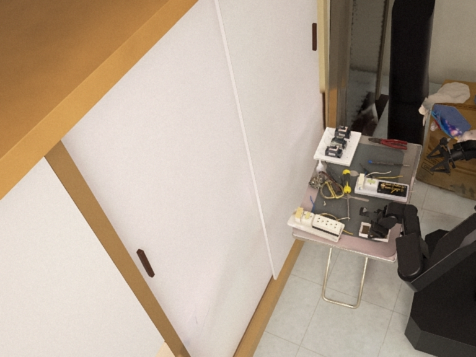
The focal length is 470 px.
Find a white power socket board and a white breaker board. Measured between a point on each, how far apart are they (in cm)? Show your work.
White power socket board: at (321, 230), depth ≈ 204.0 cm
White breaker board: at (338, 148), depth ≈ 231.3 cm
Gap in the image plane ≈ 39.4 cm
Depth gap = 231.3 - 204.0 = 27.3 cm
Total distance = sqrt(gap in the image plane^2 + depth gap^2) = sqrt(39.4^2 + 27.3^2) = 47.9 cm
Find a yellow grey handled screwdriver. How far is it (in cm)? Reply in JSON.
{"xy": [347, 187], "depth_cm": 216.8}
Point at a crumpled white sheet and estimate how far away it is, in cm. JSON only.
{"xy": [457, 96], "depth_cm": 278.5}
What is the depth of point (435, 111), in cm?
270.4
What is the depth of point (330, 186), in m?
2.214
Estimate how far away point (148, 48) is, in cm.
105.3
